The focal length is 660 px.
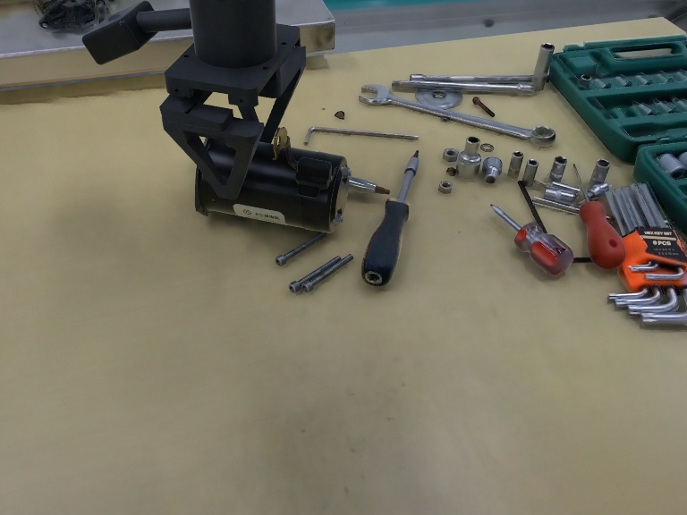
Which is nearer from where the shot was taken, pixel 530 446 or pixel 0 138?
pixel 530 446

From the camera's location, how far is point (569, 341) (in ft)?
1.55

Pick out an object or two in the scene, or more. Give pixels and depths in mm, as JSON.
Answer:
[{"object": "small red handled screwdriver", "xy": [548, 245], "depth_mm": 509}, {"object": "black handled socket driver", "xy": [385, 249], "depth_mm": 498}, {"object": "large combination wrench", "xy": [546, 133], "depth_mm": 660}]

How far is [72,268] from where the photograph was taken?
20.05 inches

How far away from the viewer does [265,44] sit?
1.457ft

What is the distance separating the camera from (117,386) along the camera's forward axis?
0.43 metres

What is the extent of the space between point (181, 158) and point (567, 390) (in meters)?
0.39

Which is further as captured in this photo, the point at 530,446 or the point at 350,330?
the point at 350,330

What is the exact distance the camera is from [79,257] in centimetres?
51.9

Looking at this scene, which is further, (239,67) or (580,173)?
(580,173)

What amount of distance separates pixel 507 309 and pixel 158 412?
257mm

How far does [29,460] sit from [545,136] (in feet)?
1.74

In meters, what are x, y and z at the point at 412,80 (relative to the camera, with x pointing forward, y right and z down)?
(0.724, 0.076, -0.194)

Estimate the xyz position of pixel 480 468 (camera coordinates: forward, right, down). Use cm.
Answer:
(39.9, 8.3, 12.7)

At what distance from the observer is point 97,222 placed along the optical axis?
0.55m

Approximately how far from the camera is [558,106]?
2.321 feet

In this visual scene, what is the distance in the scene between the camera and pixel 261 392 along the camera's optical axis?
1.422 feet

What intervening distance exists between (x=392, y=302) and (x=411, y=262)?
4.7 centimetres
